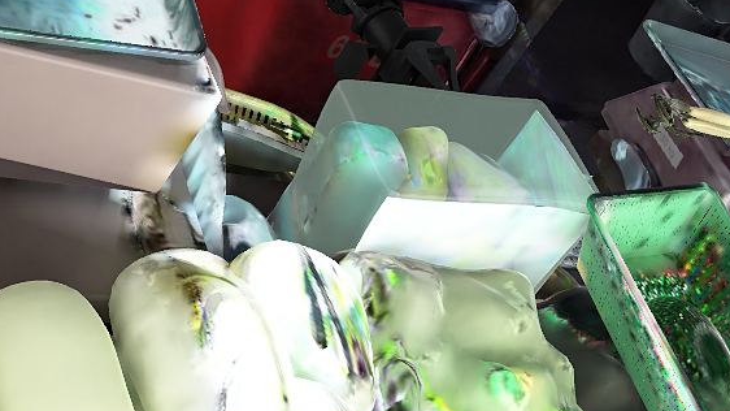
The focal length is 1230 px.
1. Give the depth of the green plastic container near (620,265) relative to the camera. Report lengths in centimetres. No need to be exact. Just the number.
115
2. how far the green plastic container near (620,265) from the translucent plastic container near (373,154)
Report lengths in centimetres. No need to be exact. Just the number.
26
3. Which sits in front relative to the camera, pixel (235,81) or the translucent plastic container near (373,154)?
translucent plastic container near (373,154)
4. How far away does pixel (117,142) sit from the point where this was shot? Report lengths in centimetres. No need to be exact. Just the number.
103
